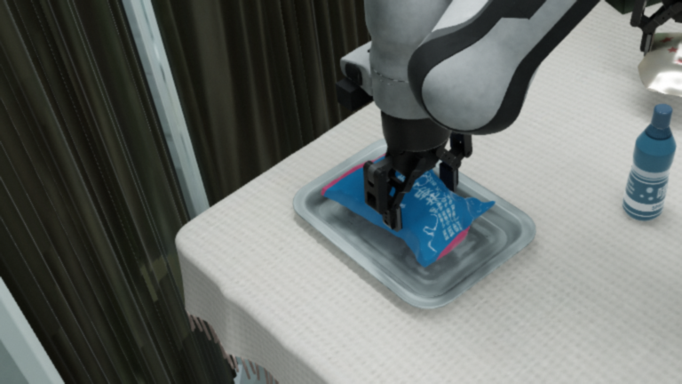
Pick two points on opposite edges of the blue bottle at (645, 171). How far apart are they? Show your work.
Actual span ≈ 4.2 cm
Edges: (630, 168), (668, 176)
Span in pixels = √((668 − 630)² + (176 − 168)²) = 39 px
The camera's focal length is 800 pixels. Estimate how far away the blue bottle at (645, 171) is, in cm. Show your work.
Distance from the camera = focal length × actual span / span in pixels = 800 × 4.2 / 39 = 86.2 cm
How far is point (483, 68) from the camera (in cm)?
61.9
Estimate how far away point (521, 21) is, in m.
0.59
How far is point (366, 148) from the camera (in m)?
1.07
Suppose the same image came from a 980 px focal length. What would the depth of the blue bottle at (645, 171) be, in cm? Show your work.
Distance from the camera = focal length × actual span / span in pixels = 980 × 4.2 / 39 = 105.5 cm
